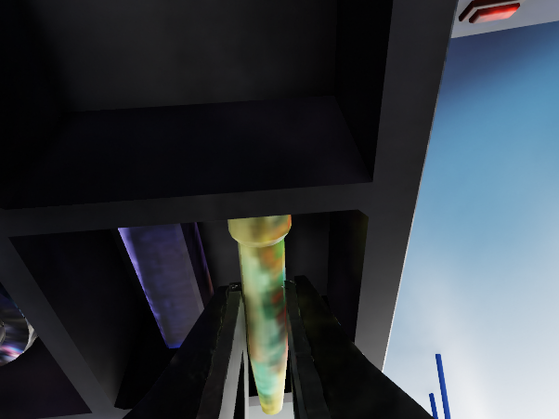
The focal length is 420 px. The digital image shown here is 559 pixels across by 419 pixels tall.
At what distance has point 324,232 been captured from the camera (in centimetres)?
11.2

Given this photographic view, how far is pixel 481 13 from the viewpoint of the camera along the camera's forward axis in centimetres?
16.5

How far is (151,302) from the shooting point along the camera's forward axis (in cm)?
10.5

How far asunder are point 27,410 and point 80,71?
0.289 feet

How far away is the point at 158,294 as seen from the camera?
10.4cm

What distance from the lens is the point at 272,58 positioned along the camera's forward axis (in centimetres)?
7.8

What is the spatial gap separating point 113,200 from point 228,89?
1.25 inches

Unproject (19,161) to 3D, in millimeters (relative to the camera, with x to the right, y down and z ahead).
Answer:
(-44, -9, 72)

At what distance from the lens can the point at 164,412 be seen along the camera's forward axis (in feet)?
0.181

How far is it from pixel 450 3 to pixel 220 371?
58 mm

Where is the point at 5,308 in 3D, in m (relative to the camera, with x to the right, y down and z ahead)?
(-0.062, 0.021, 0.100)

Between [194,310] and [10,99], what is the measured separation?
0.207ft

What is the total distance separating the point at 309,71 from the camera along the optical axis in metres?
0.080

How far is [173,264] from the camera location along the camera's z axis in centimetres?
9.6

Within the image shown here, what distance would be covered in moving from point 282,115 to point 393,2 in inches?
1.42

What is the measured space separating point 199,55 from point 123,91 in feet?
0.057

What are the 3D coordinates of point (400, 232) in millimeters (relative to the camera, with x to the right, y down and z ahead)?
(22, 4, 75)

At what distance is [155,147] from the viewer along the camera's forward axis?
75mm
